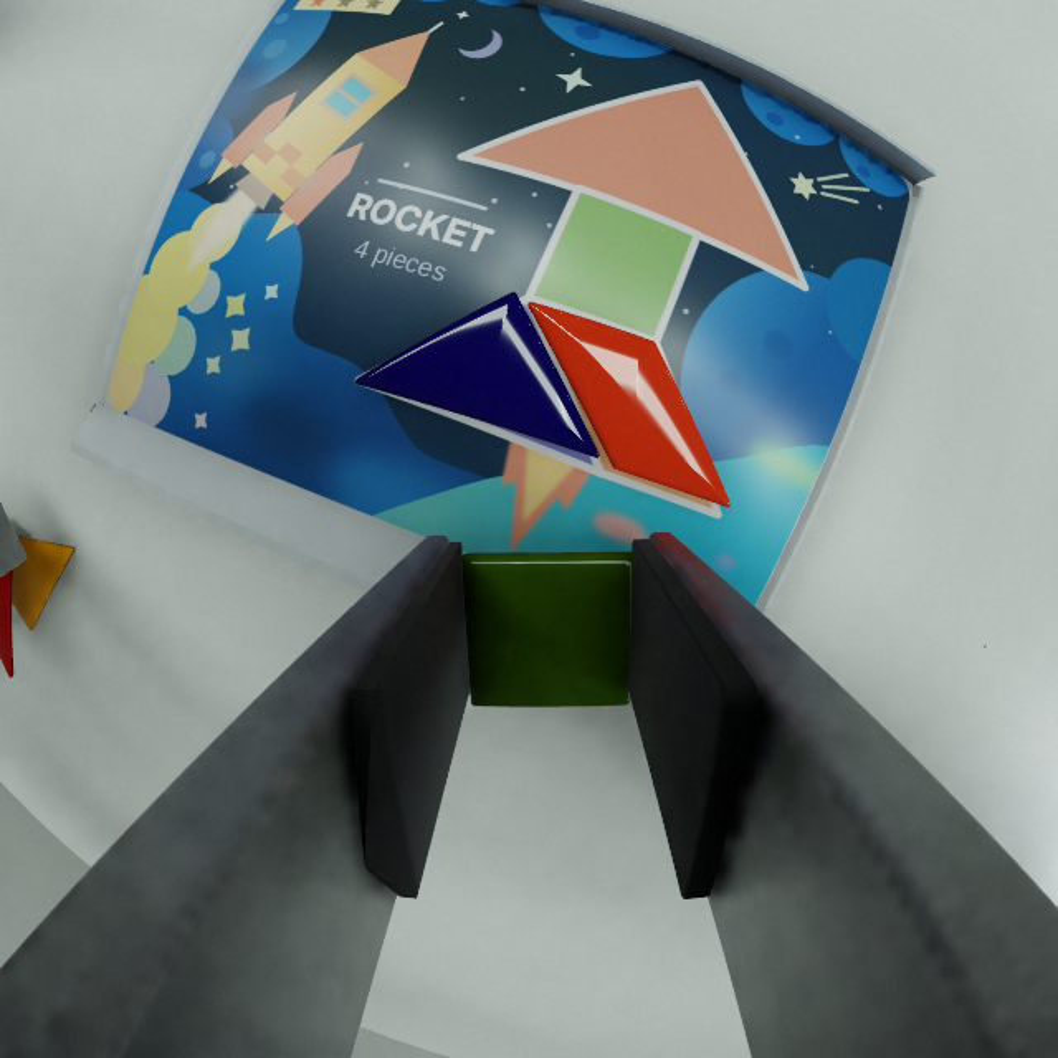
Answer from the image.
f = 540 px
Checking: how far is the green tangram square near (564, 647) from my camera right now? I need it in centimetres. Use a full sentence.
From the lens, the green tangram square near (564, 647) is about 9.2 centimetres away.

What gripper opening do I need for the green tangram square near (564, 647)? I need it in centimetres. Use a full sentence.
The real width of the green tangram square near (564, 647) is roughly 2.9 centimetres.

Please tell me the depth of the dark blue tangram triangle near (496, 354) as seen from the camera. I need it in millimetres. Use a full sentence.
The dark blue tangram triangle near (496, 354) has a depth from the camera of 111 millimetres.

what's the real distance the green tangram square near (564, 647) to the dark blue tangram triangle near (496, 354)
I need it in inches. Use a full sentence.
The real-world distance between the green tangram square near (564, 647) and the dark blue tangram triangle near (496, 354) is approximately 2.5 inches.

